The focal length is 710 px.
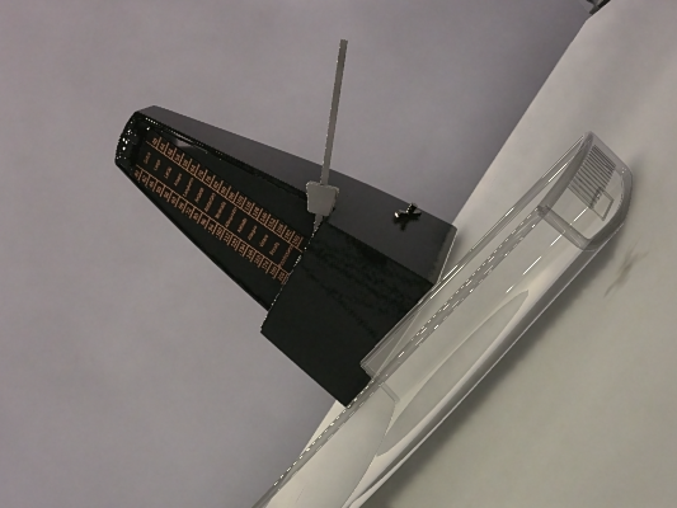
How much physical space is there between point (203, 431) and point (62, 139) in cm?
30.3

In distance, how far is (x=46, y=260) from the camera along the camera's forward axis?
67.3 cm

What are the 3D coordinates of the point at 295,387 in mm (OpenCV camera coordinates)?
(-40, 123, 652)

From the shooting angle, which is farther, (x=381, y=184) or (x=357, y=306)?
(x=381, y=184)

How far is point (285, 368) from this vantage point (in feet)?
2.134

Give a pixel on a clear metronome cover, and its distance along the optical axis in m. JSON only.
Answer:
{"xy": [418, 398], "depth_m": 0.152}

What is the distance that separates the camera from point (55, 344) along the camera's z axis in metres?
0.686

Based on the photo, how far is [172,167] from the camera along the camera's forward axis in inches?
16.04

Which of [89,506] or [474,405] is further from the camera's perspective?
[89,506]

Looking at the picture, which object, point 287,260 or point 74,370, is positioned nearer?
point 287,260

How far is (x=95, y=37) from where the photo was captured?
2.062 feet

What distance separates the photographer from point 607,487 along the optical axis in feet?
0.255

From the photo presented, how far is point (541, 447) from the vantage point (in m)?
0.102

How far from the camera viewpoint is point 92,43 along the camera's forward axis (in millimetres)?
630

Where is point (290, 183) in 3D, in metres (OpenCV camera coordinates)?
(-0.026, -0.039, 0.389)

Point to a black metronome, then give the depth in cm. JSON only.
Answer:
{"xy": [333, 285], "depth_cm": 36.6}

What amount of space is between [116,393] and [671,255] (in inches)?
25.73

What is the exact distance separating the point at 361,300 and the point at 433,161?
264mm

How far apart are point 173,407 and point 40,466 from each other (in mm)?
162
